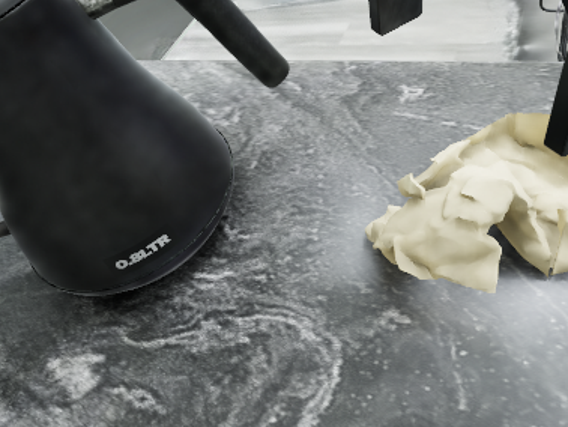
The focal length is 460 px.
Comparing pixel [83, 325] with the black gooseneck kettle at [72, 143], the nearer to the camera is the black gooseneck kettle at [72, 143].
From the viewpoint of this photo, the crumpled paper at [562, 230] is 211 mm away.
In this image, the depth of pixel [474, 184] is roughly 202 mm.
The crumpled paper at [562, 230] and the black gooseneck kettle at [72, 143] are 228 mm apart.
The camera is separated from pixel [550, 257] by 216 mm.
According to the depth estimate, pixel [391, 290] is 236 mm from the camera.
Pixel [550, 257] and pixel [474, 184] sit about 53 mm from each other.
